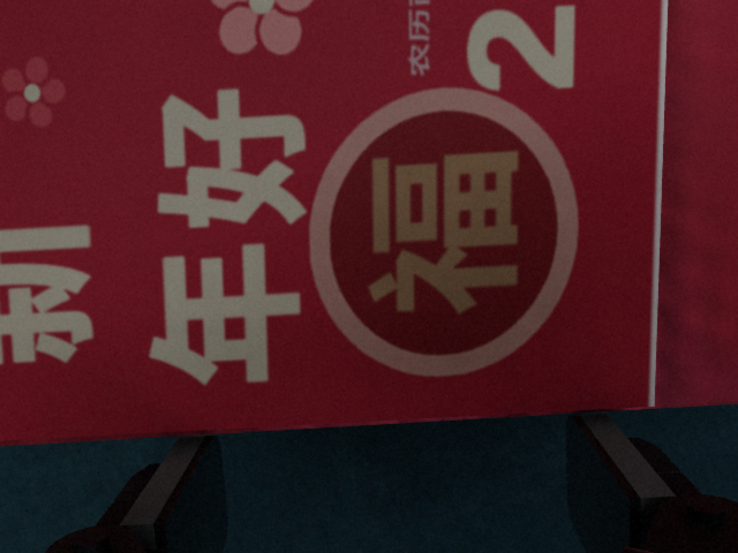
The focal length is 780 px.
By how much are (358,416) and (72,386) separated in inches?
2.00

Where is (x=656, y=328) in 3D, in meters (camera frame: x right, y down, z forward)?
(0.050, 0.009, 0.136)

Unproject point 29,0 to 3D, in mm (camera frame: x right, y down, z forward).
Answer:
(-56, -45, 129)

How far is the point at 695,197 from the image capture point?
13.8 cm

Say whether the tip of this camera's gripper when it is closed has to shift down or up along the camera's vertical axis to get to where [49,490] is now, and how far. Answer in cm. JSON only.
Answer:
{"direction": "down", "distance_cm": 2.4}

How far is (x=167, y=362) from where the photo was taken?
0.138 metres

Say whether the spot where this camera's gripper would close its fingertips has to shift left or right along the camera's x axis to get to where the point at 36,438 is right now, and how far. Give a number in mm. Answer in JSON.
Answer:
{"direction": "left", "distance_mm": 64}

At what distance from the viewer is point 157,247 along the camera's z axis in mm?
135

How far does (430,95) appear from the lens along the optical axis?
5.14 inches

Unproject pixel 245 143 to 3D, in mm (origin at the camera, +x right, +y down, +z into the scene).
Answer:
(-21, -22, 132)

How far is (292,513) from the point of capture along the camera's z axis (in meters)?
0.226

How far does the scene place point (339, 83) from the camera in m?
0.130

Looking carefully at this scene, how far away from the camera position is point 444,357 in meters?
0.137

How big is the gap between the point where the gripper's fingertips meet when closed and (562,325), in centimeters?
4.3

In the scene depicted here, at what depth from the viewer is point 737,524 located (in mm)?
101

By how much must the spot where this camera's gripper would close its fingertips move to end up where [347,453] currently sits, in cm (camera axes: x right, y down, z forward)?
(-1.1, 1.3, 7.3)

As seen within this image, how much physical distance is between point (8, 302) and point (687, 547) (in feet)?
0.371

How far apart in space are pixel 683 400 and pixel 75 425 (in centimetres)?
11.0

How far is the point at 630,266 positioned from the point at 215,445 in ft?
0.267

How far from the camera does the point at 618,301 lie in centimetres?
13.6

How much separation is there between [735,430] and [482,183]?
13.5 cm

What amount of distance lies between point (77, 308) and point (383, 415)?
0.185 ft
